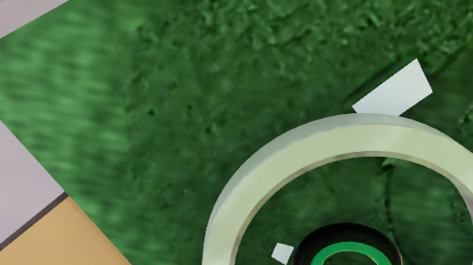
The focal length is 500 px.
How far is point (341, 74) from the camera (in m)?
0.145
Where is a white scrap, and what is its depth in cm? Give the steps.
Location: (413, 86)
Endpoints: (372, 113), (424, 75)
Apparent size = √((424 - 372)² + (113 - 75)²) = 64 px
Real size ≈ 1.8 cm
Distance = focal length × real size / apparent size = 500 × 1.8 / 64 = 14.1 cm
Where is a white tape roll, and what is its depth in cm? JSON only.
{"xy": [254, 185], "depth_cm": 14.2}
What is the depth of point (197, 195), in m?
0.158
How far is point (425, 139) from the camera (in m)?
0.139
